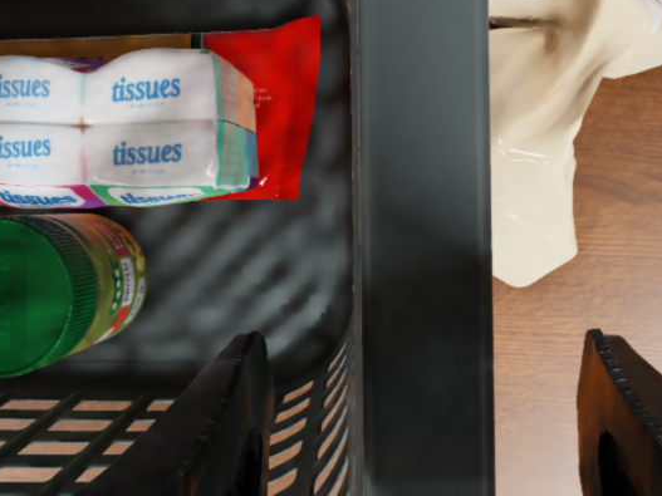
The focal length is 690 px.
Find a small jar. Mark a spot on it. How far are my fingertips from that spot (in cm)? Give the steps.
Where the fingertips would meet: pixel (426, 372), depth ~ 9.7 cm
Small jar: pixel (122, 305), depth ~ 32.7 cm
Forward = object depth - fingertip depth = 32.7 - 9.7 = 23.0 cm
Right of the fingertips ~ -12.7 cm
Down from the fingertips ~ 2.8 cm
Distance = sqrt(forward**2 + right**2 + down**2) = sqrt(23.0**2 + (-12.7)**2 + 2.8**2) = 26.4 cm
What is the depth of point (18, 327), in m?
0.28
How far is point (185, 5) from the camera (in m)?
0.36
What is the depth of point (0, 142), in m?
0.27
